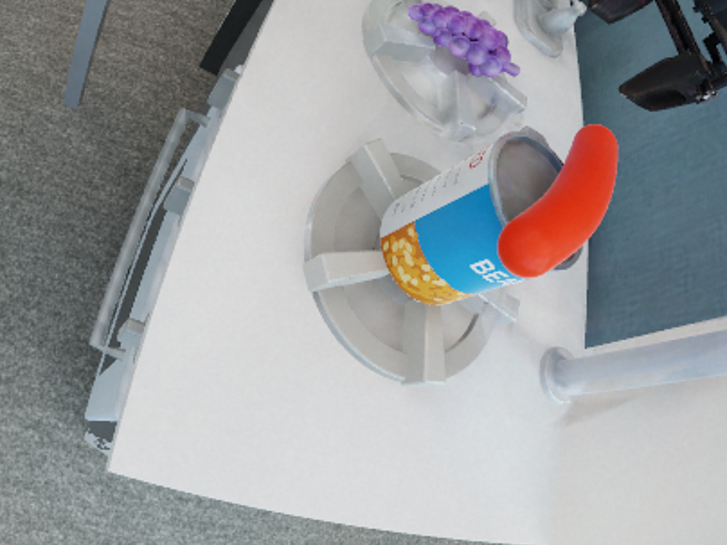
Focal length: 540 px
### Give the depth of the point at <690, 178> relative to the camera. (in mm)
~373 millimetres

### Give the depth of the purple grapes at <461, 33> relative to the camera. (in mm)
~329 millimetres

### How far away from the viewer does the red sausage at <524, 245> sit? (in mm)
~176 millimetres

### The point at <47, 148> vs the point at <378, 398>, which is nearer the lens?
the point at <378, 398>

